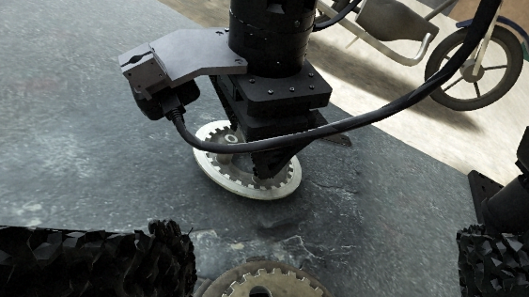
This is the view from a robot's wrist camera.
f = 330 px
Input: fingers -> the surface at <153, 71>: lateral, vertical, depth?
Output: Left: 3.4 inches / up: 2.4 inches / forward: 4.7 inches
